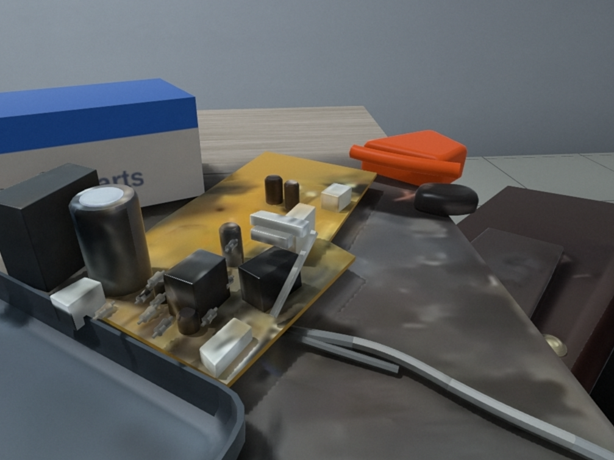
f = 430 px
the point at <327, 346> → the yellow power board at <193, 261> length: 41 mm
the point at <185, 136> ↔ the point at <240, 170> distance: 31 mm
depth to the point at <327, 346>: 111 mm
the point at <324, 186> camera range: 186 mm
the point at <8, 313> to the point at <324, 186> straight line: 124 mm
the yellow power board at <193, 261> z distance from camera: 110 mm
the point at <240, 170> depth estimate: 200 mm
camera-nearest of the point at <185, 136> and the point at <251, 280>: the point at <251, 280>
